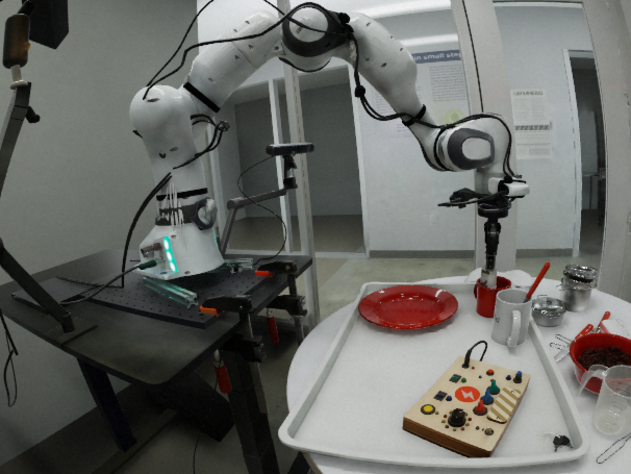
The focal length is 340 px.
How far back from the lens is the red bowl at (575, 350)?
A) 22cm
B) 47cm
B) 47cm
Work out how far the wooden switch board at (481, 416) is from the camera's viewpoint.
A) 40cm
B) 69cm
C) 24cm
A) 40cm
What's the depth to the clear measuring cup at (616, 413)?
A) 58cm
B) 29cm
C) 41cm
B) 29cm
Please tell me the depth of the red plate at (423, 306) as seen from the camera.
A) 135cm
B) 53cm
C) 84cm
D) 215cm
C) 84cm
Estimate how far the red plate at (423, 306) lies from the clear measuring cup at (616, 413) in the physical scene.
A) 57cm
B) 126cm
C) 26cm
A) 57cm
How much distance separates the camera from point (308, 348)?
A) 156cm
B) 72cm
B) 72cm
